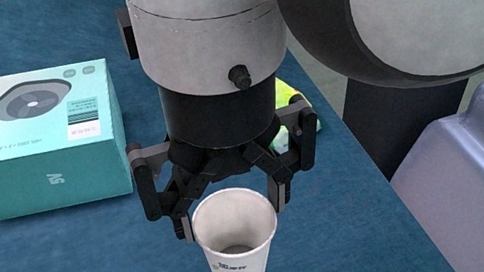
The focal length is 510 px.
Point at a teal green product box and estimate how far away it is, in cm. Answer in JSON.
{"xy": [77, 133], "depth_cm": 56.7}
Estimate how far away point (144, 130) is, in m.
0.704
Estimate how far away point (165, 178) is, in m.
0.643
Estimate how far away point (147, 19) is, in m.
0.253
